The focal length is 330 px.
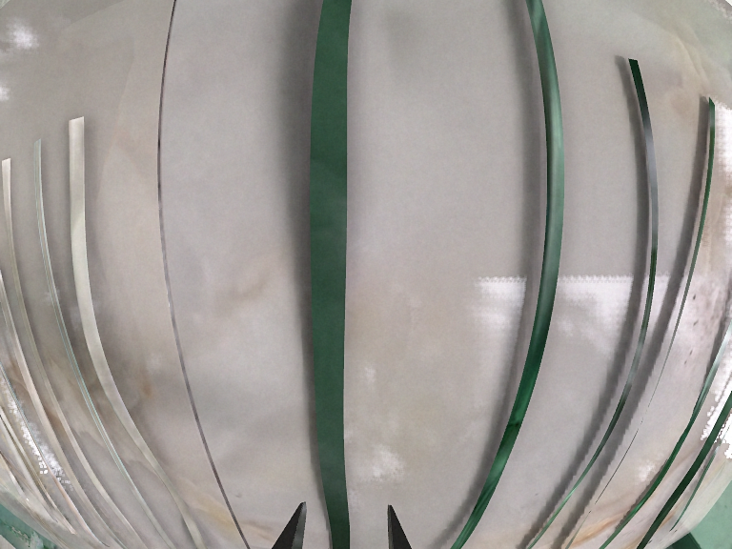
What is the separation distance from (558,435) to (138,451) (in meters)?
0.220

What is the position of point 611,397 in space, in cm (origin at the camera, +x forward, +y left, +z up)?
(12.7, -12.4, -6.2)

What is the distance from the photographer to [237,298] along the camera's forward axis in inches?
4.42

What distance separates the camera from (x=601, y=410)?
128 millimetres

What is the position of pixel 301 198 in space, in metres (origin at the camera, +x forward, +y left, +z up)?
(0.104, 0.021, 0.025)

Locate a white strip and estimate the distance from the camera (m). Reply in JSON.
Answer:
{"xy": [74, 183], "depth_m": 0.093}

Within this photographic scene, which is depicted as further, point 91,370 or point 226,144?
point 91,370

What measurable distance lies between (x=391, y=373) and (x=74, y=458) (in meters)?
0.232

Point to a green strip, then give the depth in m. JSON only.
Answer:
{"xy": [548, 90], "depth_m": 0.089}

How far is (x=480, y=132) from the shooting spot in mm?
99

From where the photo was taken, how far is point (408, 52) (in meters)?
0.092

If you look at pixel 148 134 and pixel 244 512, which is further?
pixel 244 512

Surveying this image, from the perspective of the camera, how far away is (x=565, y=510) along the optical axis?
5.90 inches

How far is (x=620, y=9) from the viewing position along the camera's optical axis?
0.268 ft

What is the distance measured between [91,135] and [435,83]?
13.7 centimetres

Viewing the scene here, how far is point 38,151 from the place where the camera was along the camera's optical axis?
0.304ft

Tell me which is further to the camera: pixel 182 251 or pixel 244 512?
pixel 244 512

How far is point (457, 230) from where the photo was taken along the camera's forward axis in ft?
0.351

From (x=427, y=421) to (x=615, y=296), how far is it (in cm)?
9.7
